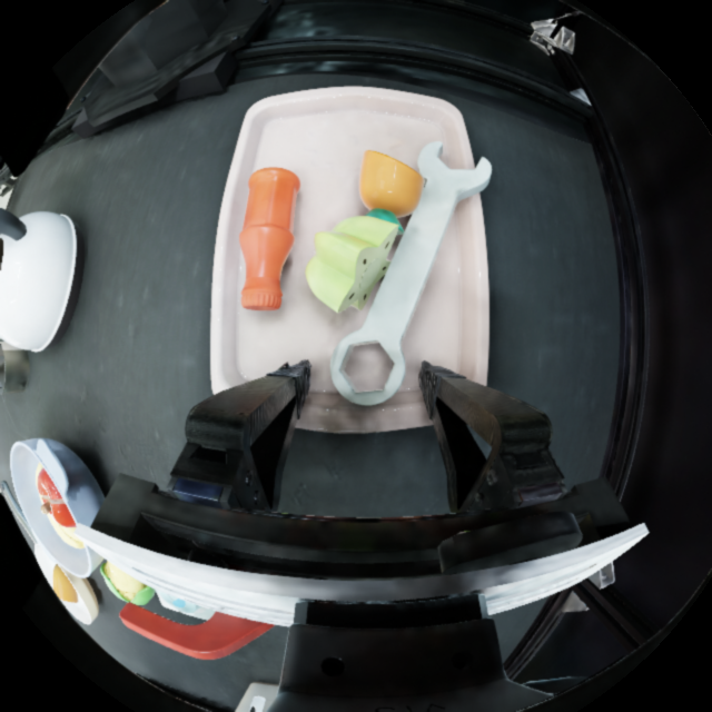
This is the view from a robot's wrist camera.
**Question:** Give me the range from the camera to the toy bottle located at [275, 199]. Measure in m. Leave out the unit.
**Answer:** 0.125

**Question:** Give me the range from the camera to the grey toy wrench located at [447, 186]. Measure in m. Leave out the unit.
**Answer:** 0.134

**Question:** Give me the range from the camera to the orange toy located at [398, 187]. Measure in m. Leave out the unit.
**Answer:** 0.120

**Question:** Give me the range from the camera to the green toy food located at [340, 256]. Measure in m. Leave out the unit.
**Answer:** 0.111

**Question:** Give me the range from the camera to point [188, 626]. Measure in m. Leave out the unit.
**Answer:** 0.100

**Question:** Give me the range from the camera to point [584, 211]. Measure in m. Leave out the unit.
**Answer:** 0.155

**Question:** does the camera sit more than 0.015 m from point [587, 557]
Write 1 for yes and 0 for no.
**Answer:** 1

**Question:** How far away does point [544, 474] sit from the point where this was shot (m)? Leave out the unit.
**Answer:** 0.064

